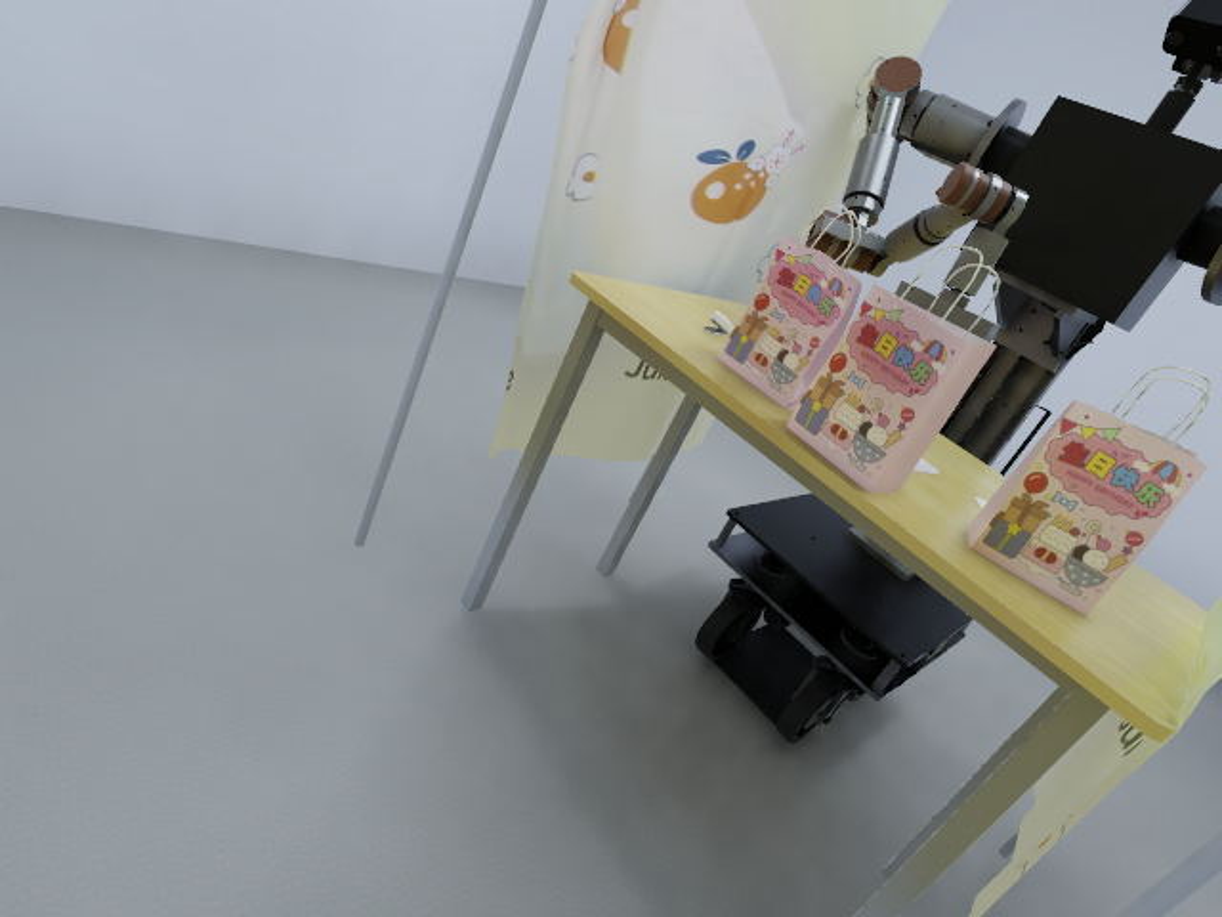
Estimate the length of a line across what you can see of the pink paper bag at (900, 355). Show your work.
Actual size ~ 16.4 cm
Endpoints: (850, 322), (962, 397)
Apparent size = sqrt((962 - 850)**2 + (397 - 322)**2) = 135 px
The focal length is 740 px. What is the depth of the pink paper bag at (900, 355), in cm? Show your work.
Depth = focal length * actual size / apparent size = 740 * 16.4 / 135 = 89.9 cm
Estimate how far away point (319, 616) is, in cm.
137.6
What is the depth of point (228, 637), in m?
1.255
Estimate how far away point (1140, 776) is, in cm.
213.5
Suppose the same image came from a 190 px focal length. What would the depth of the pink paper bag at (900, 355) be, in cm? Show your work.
Depth = focal length * actual size / apparent size = 190 * 16.4 / 135 = 23.1 cm
